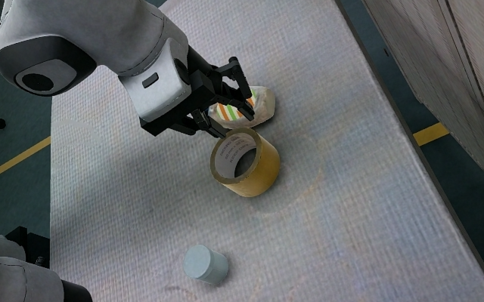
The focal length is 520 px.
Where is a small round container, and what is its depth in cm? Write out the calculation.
Location: (221, 271)
Edges: (210, 283), (222, 255)
Apparent size = sqrt((222 - 210)^2 + (283 - 255)^2) = 30 px
True size: about 4.5 cm
Depth = focal length * true size / apparent size = 520 * 4.5 / 30 = 78.0 cm
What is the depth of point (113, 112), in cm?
110.3
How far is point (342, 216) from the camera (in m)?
0.719
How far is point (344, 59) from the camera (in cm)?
82.9
